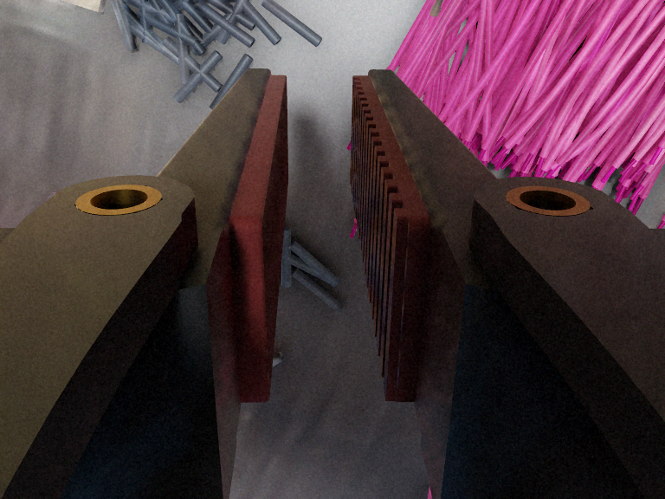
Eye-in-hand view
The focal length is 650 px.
Which is more close to camera, the spot at pixel (480,314) or the thin pink rod at pixel (507,145)? Answer in JSON.
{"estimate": "spot at pixel (480,314)"}
What is the distance between the camera and the spot at pixel (74,70)? I need it in cm. A rough figure will do. Answer in JSON.
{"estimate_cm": 20}
Work out how far the grey cylinder at pixel (328,297) is from the camera's viewpoint. I need it in cm. A rough figure will do. Answer in JSON.
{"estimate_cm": 22}
Which is nearer to us in this shot, the spot at pixel (79,38) or the spot at pixel (461,196)? Answer in JSON.
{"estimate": "spot at pixel (461,196)"}
How big is the depth gap between the spot at pixel (23,148) and the spot at pixel (407,285)? I need it in cm. A rough figure will do. Answer in JSON.
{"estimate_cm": 15}
How far is the thin pink rod at pixel (507,145) from the grey cylinder at pixel (328,297)? I need it in cm. A rough figure will do. Answer in JSON.
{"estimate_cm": 8}
I'd like to know the distance between the loose dark gray sleeves at pixel (162,9) and the spot at pixel (407,285). I need it in cm. A rough figure will do. Answer in JSON.
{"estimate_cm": 16}
